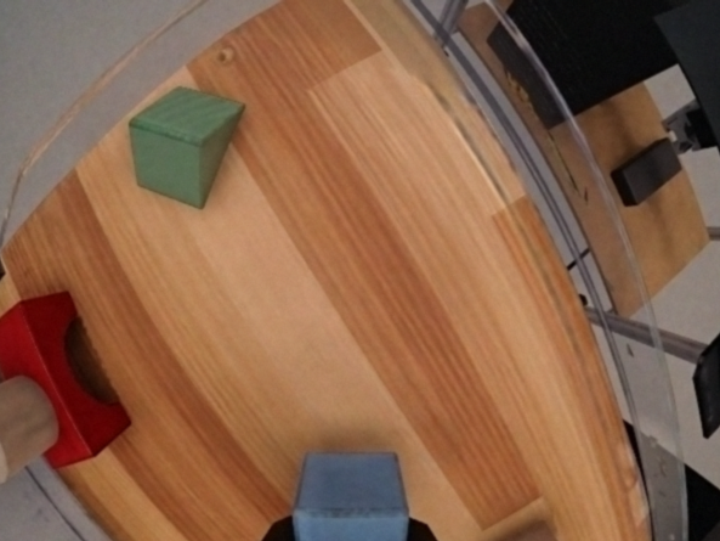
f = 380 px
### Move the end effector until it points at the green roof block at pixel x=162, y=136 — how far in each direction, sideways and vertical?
Left: 2.2 inches, up: 4.9 inches.

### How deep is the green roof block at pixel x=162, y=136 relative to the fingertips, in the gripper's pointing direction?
~0.5 inches.

